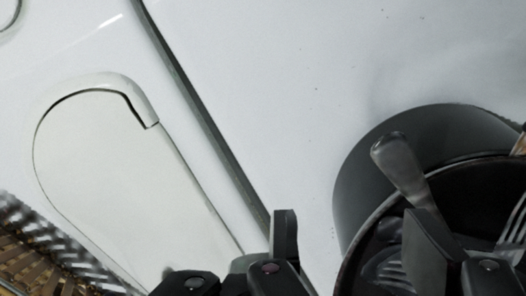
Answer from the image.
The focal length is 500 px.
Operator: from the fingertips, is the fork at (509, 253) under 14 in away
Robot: yes
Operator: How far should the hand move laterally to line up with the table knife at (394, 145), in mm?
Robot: Close to 45 mm right.
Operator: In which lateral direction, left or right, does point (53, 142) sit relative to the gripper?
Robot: Looks like left.
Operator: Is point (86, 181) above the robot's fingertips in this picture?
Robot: Yes.
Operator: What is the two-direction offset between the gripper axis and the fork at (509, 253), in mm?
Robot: Go 145 mm right and 92 mm down.
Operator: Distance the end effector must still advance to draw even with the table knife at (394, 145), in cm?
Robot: The table knife at (394, 145): 10.8 cm.
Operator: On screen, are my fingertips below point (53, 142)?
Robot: Yes.
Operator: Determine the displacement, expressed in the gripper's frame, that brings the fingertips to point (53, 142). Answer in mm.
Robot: Go 206 mm left, 41 mm down and 265 mm forward.
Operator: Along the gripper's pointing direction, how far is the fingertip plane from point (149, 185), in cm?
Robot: Approximately 27.3 cm.
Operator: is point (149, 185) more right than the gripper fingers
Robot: no
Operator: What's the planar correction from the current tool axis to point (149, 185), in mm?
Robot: The sideways and vertical offset from the gripper's axis to point (149, 185) is 127 mm left and 84 mm down.
